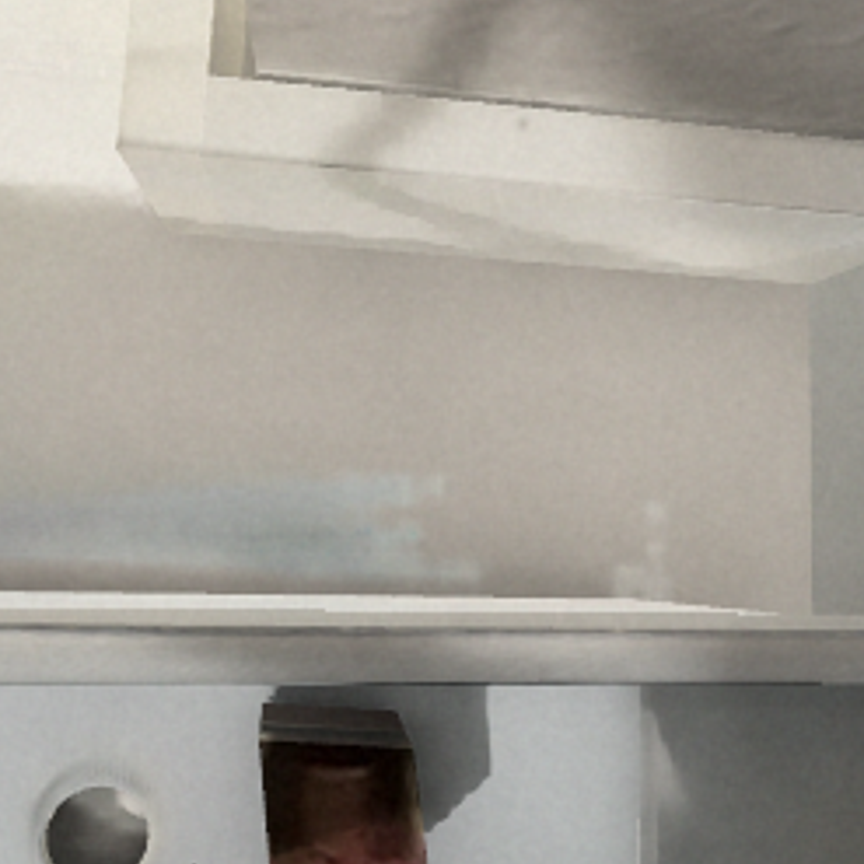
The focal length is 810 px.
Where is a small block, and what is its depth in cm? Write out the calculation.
Position in the image: (313, 774)
Opposite edges: (266, 824), (422, 811)
Size in the image = sqrt((422 - 266)**2 + (824 - 811)**2) = 157 px
Real size ~ 2.9 cm
Depth = focal length * real size / size in the image = 810 * 2.9 / 157 = 15.0 cm
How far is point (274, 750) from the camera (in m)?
0.152
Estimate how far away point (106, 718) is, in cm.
17.2
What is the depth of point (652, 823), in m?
0.181
